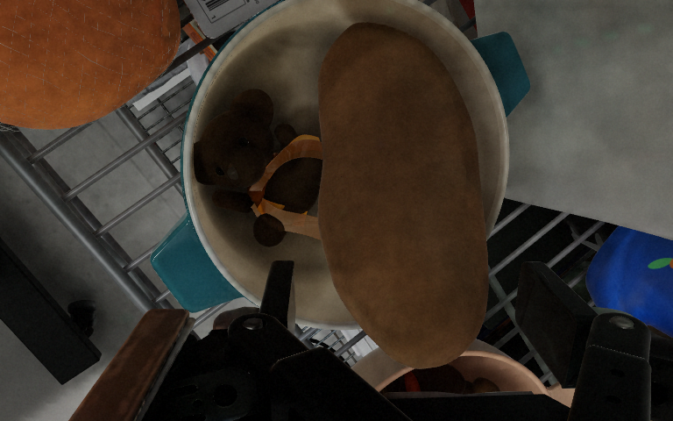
What's the range from the camera to the small brown teddy bear located at column 241, row 143?
A: 43.9 cm B: 20.2 cm
-> B
distance the small brown teddy bear located at column 241, row 143 and pixel column 273, row 381
A: 6.5 cm B: 43.0 cm C: 12.2 cm D: 22.9 cm
-> C
I want to know how far pixel column 651, row 217 is from pixel column 225, row 289.
A: 15.7 cm B: 7.5 cm
-> A
From the camera, how far is pixel column 524, row 143?
A: 23.7 cm B: 70.4 cm C: 13.7 cm D: 40.8 cm
-> A
